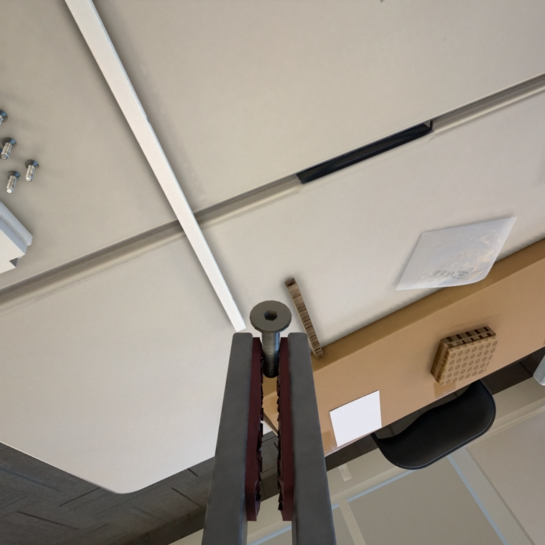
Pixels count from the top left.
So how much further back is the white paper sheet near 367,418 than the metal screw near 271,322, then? roughly 70.3 cm
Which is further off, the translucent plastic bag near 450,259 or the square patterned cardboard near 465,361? the square patterned cardboard
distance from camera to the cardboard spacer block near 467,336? roughly 70.3 cm
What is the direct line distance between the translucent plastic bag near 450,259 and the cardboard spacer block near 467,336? roughly 19.9 cm
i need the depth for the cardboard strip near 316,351 roughly 64.9 cm
